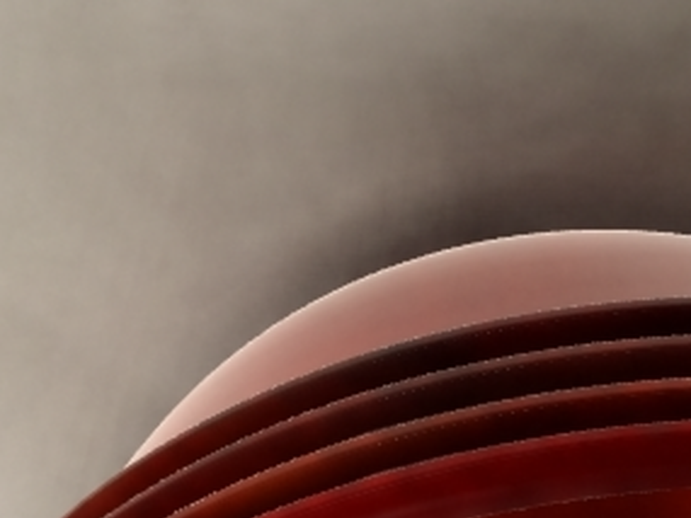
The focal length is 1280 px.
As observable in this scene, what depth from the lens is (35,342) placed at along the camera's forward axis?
17.7 centimetres

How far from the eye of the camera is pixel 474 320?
120 millimetres

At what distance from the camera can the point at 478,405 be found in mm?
105

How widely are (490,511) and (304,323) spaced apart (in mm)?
50

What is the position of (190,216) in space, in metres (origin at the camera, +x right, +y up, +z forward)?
(-0.020, 0.006, 0.167)

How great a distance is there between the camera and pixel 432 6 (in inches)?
6.00

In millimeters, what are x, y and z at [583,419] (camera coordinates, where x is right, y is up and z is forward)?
(18, -12, 99)

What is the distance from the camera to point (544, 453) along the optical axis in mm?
95

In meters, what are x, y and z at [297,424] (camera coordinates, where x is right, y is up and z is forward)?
(-0.004, -0.014, 0.107)

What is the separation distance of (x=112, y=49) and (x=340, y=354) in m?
0.053

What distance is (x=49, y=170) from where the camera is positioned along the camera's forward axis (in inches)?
6.38

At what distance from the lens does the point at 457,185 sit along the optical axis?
0.166 m

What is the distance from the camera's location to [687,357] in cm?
10.3

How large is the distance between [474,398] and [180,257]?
74mm

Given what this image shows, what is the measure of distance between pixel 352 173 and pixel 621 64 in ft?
0.115

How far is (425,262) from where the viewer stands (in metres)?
0.147
